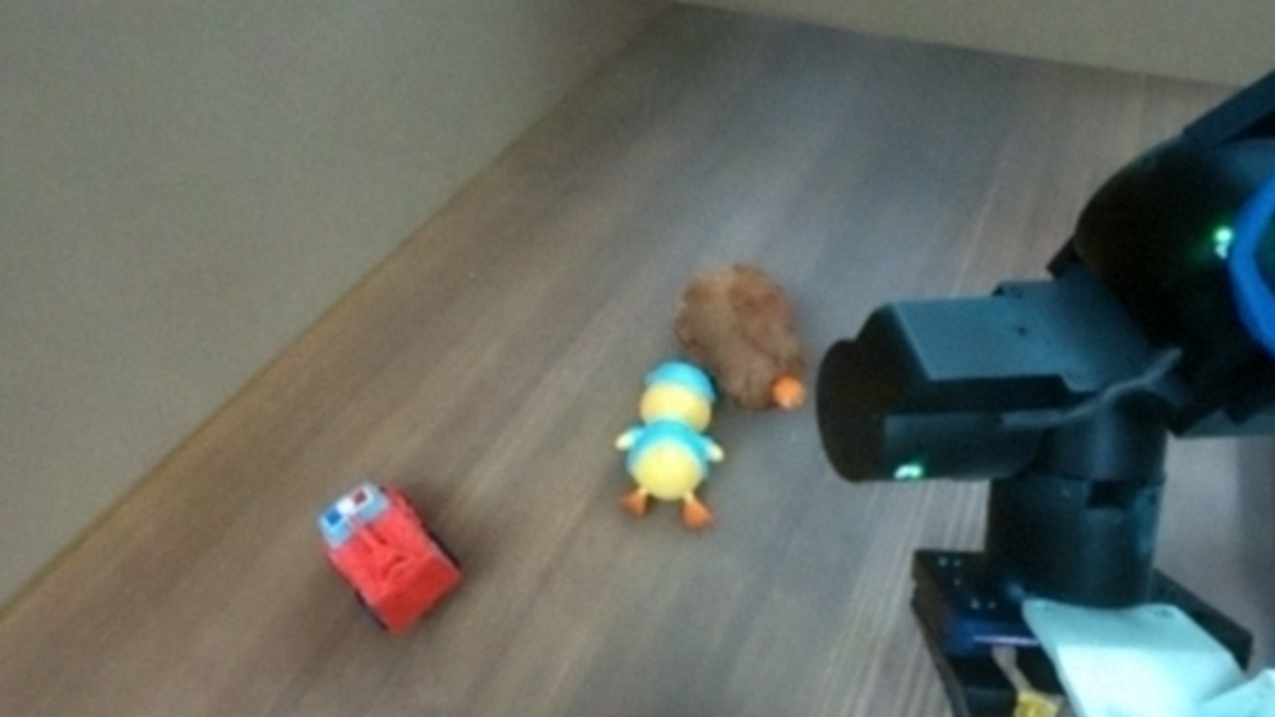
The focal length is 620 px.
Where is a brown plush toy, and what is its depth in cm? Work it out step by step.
Location: (725, 338)
Endpoints: (712, 268), (769, 410)
Apparent span = sqrt((769 - 712)^2 + (410 - 268)^2) = 153 px
True span: about 11.9 cm
Depth = focal length * true span / apparent span = 620 * 11.9 / 153 = 48.2 cm
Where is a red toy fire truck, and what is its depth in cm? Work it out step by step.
Location: (400, 578)
Endpoints: (340, 499), (429, 606)
Apparent span = sqrt((429 - 340)^2 + (606 - 499)^2) = 139 px
True span: about 8.8 cm
Depth = focal length * true span / apparent span = 620 * 8.8 / 139 = 39.3 cm
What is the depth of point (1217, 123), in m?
0.184
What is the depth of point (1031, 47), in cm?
76.4
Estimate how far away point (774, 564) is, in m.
0.417
